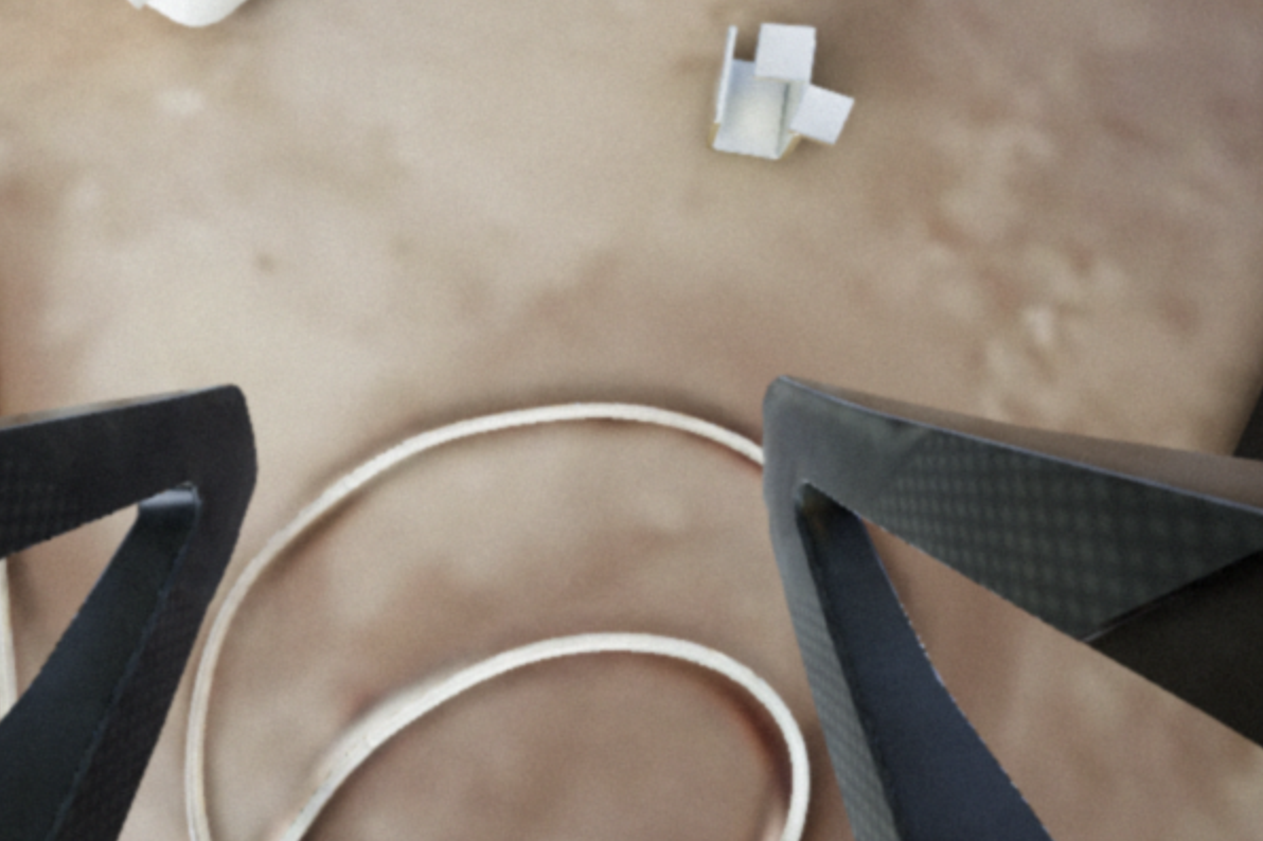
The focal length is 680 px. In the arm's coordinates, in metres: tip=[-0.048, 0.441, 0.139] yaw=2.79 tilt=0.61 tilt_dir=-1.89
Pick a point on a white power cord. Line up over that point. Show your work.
White power cord: pixel (424, 439)
Going straight down, the gripper lands at: (545, 450)
Error right in the picture ≈ -0.034 m
Error up in the picture ≈ 0.003 m
Picture right, in the arm's axes = (cos(yaw), sin(yaw)) = (cos(2.79), sin(2.79)) = (-0.939, 0.344)
Picture up, in the arm's axes = (-sin(yaw), cos(yaw)) = (-0.344, -0.939)
Move = error right · picture right + error up · picture up = -0.034 · (-0.939, 0.344) + 0.003 · (-0.344, -0.939) = (0.031, -0.015) m
New position = tip + move = (-0.048, 0.441) + (0.031, -0.015) = (-0.017, 0.426) m
Distance to move = √(0.031² + (-0.015)²) = 0.034 m
Lined up before the move (within 0.02 m)? 0.034 ≥ 0.02, so no
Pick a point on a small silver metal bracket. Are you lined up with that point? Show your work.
Small silver metal bracket: pixel (763, 104)
Going straight down, the gripper lands at: (545, 450)
Error right in the picture ≈ 0.069 m
Error up in the picture ≈ 0.107 m
Picture right, in the arm's axes = (cos(yaw), sin(yaw)) = (cos(2.79), sin(2.79)) = (-0.939, 0.344)
Picture up, in the arm's axes = (-sin(yaw), cos(yaw)) = (-0.344, -0.939)
Move = error right · picture right + error up · picture up = 0.069 · (-0.939, 0.344) + 0.107 · (-0.344, -0.939) = (-0.102, -0.077) m
New position = tip + move = (-0.048, 0.441) + (-0.102, -0.077) = (-0.150, 0.364) m
Distance to move = √((-0.102)² + (-0.077)²) = 0.128 m
Lined up (within 0.02 m)? 0.128 ≥ 0.02, so no
